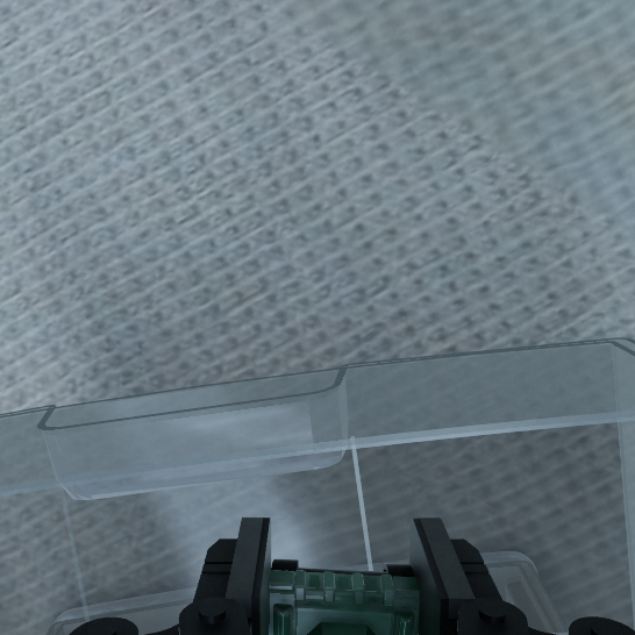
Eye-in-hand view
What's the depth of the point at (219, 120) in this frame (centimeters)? 29.3
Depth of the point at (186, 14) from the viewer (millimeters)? 285
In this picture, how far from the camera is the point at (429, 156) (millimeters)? 297
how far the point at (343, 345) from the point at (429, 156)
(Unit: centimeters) 8.6
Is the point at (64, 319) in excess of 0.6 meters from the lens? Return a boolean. false
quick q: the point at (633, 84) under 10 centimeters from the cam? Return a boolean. false
